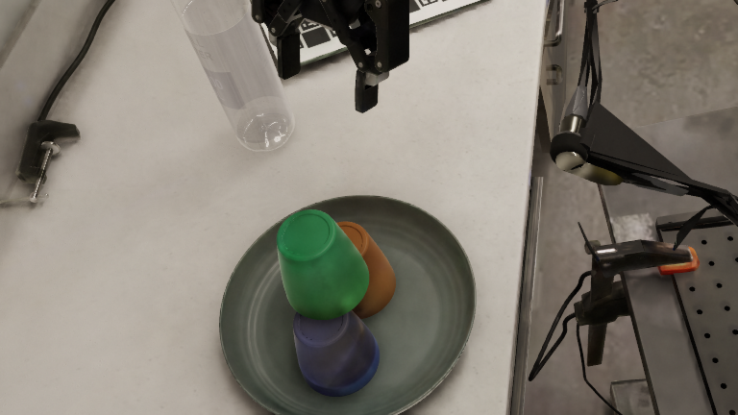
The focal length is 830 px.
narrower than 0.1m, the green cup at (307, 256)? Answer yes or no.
Yes
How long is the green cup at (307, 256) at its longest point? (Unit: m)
0.100
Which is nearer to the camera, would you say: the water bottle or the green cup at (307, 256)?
green cup
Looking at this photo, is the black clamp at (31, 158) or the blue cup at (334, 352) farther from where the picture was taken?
black clamp
